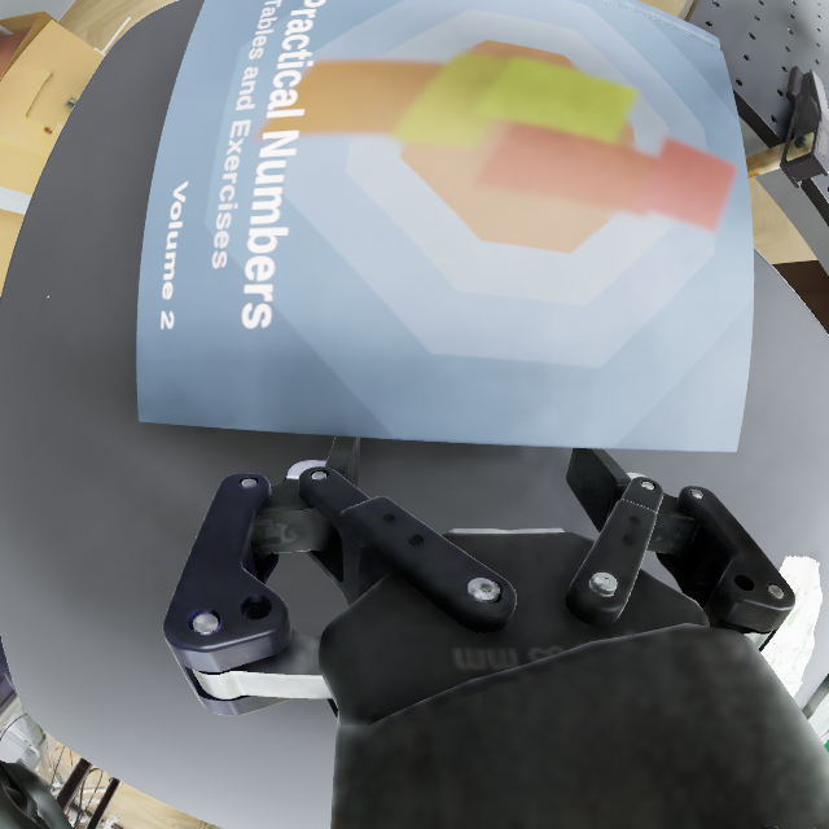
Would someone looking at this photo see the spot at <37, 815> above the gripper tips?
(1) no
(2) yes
1
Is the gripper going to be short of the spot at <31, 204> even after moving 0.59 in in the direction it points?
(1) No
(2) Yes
2
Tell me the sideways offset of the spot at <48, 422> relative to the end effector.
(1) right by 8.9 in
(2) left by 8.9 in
2
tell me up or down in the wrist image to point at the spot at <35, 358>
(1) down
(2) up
2
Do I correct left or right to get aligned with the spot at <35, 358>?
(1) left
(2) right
1
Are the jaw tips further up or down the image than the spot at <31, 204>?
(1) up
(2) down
2
